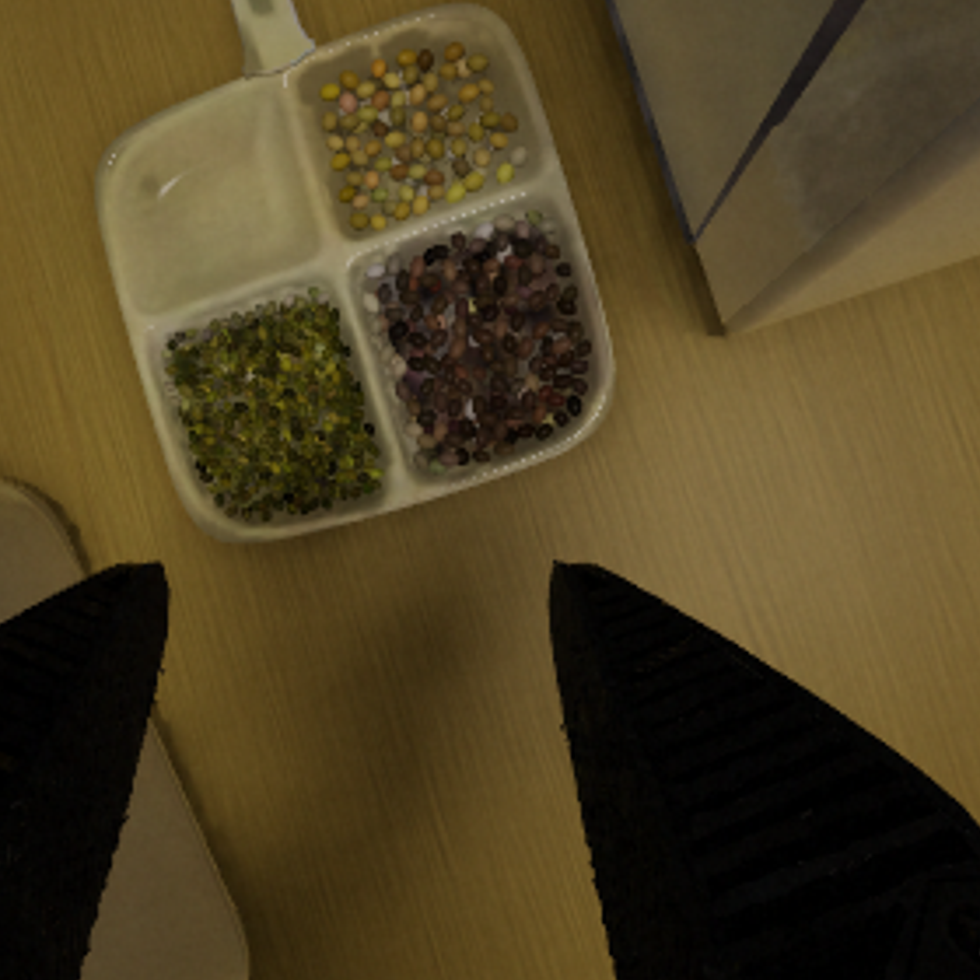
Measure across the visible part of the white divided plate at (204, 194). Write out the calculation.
Physical size ≈ 16.7 cm
Opposite edges: (116, 292), (559, 165)
Apparent size = sqrt((559 - 116)^2 + (292 - 165)^2) = 461 px
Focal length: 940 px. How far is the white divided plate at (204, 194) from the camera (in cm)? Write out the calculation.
Depth = focal length * physical size / apparent size = 940 * 16.7 / 461 = 34.1 cm
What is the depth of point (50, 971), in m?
0.09
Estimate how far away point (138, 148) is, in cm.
35.3
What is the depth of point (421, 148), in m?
0.34
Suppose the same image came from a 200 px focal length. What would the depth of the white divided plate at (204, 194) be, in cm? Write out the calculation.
Depth = focal length * physical size / apparent size = 200 * 16.7 / 461 = 7.2 cm
